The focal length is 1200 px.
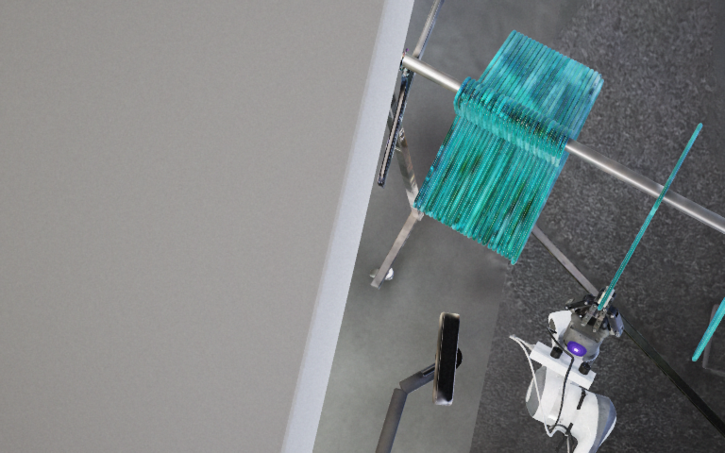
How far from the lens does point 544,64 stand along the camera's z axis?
240.1cm

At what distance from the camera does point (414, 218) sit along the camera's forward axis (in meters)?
3.68

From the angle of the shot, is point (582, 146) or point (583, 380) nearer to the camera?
point (582, 146)

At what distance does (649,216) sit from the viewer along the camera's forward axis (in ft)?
7.35

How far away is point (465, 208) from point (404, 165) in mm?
726

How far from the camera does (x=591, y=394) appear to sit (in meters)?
2.45

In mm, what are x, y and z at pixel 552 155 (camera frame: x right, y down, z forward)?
(350, -131, 2212)

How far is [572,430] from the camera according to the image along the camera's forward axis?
2.43 m

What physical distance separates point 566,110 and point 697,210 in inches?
13.68

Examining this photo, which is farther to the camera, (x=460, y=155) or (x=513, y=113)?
(x=460, y=155)

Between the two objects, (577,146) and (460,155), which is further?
(460,155)

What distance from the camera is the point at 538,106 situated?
2348mm

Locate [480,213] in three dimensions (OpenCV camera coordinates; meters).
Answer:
(0.233, -0.025, 2.360)

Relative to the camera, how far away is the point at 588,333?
2.40m

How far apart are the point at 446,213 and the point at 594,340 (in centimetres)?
39.0

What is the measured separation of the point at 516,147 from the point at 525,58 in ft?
0.68

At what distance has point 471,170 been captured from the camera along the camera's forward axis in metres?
2.35
